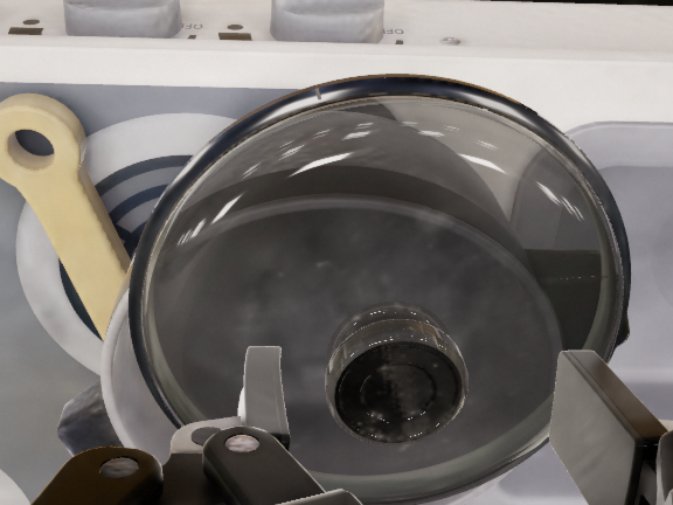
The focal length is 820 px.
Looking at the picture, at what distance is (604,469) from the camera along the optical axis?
0.484 ft

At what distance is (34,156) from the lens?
0.243 metres

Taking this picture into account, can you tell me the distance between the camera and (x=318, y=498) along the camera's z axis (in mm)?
102

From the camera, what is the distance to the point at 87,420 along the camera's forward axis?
22.8 cm

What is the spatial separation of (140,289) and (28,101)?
0.243ft

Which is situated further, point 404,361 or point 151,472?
point 404,361

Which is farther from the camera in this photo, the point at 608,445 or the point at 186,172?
the point at 186,172

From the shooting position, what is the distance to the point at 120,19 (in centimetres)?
26.3

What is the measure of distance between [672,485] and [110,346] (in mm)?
141

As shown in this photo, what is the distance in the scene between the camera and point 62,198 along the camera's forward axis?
0.242 metres

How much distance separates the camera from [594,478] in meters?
0.152

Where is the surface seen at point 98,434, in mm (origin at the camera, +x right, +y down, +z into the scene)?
(-67, 51, 231)

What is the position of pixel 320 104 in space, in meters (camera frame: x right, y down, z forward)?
(-0.003, -0.031, 0.174)

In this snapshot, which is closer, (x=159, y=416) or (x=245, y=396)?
(x=245, y=396)

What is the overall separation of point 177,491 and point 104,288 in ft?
0.505

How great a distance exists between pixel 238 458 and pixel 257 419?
1.7cm

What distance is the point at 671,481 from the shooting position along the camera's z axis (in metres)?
0.118

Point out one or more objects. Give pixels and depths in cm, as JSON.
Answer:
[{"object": "wooden utensil", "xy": [83, 235], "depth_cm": 25.0}]
